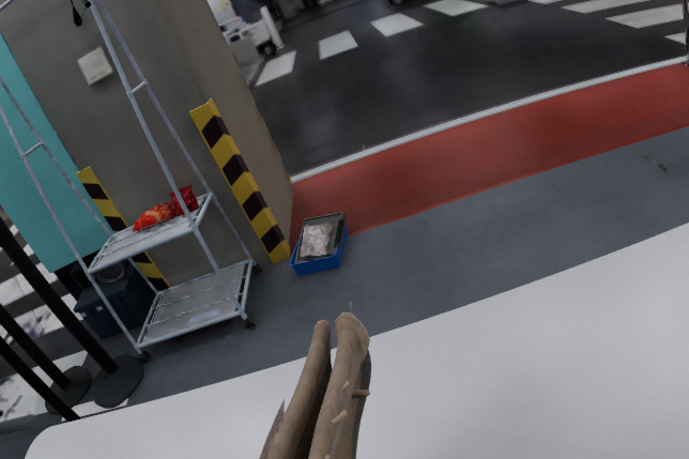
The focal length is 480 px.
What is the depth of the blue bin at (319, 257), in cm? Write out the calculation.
Physical size ≈ 23.6 cm
Opposite edges: (294, 248), (346, 239)
Size in pixels = √((346 − 294)² + (248 − 239)²) = 53 px
Distance = focal length × physical size ÷ size in pixels = 480 × 23.6 ÷ 53 = 213.7 cm
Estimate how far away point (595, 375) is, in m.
0.32
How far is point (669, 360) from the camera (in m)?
0.30
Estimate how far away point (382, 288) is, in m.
1.78
